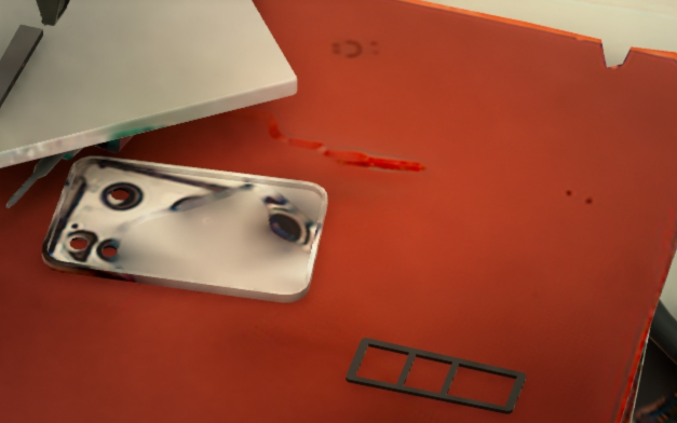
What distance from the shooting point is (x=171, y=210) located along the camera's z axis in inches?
25.57

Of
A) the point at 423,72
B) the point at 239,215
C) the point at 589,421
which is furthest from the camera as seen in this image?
the point at 423,72

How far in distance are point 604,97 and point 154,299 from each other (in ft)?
0.441

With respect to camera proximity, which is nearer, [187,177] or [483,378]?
[483,378]

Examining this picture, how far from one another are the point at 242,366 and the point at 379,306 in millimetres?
37

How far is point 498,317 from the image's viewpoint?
630 millimetres

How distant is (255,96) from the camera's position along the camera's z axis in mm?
650

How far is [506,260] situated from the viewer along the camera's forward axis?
25.37 inches

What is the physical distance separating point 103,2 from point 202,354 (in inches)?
4.12

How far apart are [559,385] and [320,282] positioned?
0.062 meters

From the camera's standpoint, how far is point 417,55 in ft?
2.294

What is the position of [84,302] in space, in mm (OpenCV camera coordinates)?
(-58, 21, 627)

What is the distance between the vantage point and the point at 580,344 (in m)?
0.625

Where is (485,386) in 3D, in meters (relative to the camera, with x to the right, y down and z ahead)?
(0.033, 0.039, 0.614)

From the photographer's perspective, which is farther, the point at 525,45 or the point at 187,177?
the point at 525,45

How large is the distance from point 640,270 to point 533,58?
0.263 feet

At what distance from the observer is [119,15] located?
0.670 meters

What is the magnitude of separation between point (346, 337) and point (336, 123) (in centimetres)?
7.5

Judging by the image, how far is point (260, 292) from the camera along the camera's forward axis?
629 millimetres

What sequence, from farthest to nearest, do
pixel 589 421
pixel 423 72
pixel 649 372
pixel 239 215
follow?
pixel 649 372 > pixel 423 72 > pixel 239 215 > pixel 589 421

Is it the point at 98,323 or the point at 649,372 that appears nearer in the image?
the point at 98,323

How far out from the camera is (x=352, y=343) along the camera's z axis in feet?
2.039

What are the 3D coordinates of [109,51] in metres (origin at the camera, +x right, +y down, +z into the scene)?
(-0.055, -0.039, 0.659)
